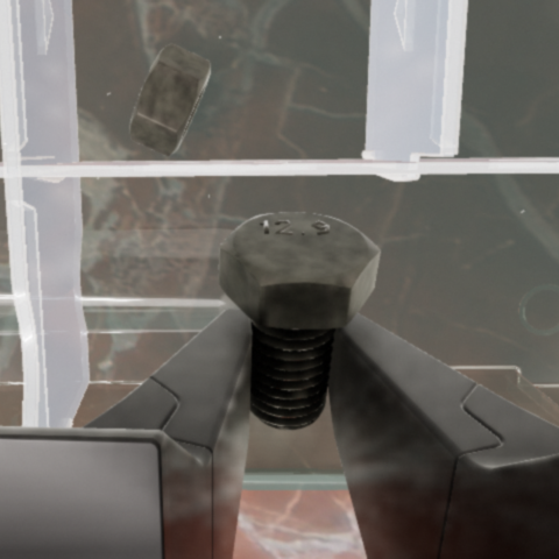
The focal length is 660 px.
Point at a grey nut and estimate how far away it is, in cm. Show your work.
Position in the image: (178, 85)
Edges: (147, 147), (189, 52)
Apparent size = √((189 − 147)² + (147 − 52)²) = 104 px
Real size ≈ 2.3 cm
Distance = focal length × real size ÷ apparent size = 660 × 2.3 ÷ 104 = 14.6 cm
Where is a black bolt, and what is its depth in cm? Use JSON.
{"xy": [303, 281], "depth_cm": 9.0}
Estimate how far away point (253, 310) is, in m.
0.094
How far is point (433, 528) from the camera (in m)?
0.068
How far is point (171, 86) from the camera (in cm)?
14.1
